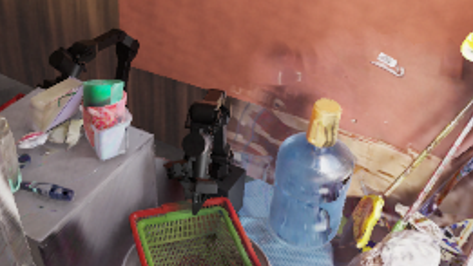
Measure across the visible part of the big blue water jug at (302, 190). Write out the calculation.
True size ≈ 24.1 cm
Opposite edges: (273, 184), (343, 199)
Size in the image = √((343 - 273)² + (199 - 184)²) = 72 px
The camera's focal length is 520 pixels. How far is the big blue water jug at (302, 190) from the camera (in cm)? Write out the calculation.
Depth = focal length × true size / size in the image = 520 × 24.1 / 72 = 174.1 cm
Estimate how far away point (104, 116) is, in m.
1.10
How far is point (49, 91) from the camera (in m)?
1.17
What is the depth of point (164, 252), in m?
1.26
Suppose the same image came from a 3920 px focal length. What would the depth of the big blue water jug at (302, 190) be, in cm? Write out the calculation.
Depth = focal length × true size / size in the image = 3920 × 24.1 / 72 = 1312.1 cm
